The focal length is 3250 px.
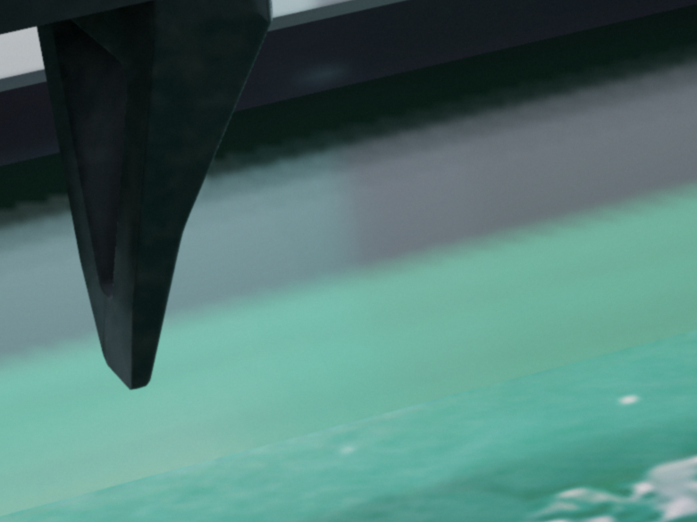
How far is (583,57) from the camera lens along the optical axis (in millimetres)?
961

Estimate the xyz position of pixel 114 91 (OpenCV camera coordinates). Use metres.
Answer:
(-0.038, -0.028, 0.531)

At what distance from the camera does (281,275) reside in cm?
79.2

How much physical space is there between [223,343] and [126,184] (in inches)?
9.57

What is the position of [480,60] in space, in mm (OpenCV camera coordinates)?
(40, -60, 976)

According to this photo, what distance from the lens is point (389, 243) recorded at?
0.81m

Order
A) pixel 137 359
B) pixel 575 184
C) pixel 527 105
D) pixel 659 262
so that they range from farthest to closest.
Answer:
pixel 527 105
pixel 575 184
pixel 659 262
pixel 137 359

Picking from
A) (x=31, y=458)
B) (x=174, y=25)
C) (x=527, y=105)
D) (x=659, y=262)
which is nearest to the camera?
(x=174, y=25)

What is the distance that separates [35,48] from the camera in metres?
1.08

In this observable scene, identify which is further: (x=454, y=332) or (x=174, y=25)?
(x=454, y=332)

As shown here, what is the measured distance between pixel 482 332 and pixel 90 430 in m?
0.09

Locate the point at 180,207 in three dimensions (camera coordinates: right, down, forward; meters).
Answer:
(-0.026, -0.008, 0.504)

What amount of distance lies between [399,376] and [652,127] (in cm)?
19.2

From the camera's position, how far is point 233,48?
0.49 m

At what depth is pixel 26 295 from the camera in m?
0.81

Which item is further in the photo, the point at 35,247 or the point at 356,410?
the point at 35,247

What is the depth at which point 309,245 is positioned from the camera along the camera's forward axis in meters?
0.81

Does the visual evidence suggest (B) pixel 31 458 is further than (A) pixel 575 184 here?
No

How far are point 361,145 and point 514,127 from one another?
43 millimetres

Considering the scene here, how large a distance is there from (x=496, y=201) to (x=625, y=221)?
0.04 meters

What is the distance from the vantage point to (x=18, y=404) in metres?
0.72

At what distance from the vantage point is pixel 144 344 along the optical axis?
0.52 m

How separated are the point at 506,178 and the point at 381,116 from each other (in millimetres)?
88
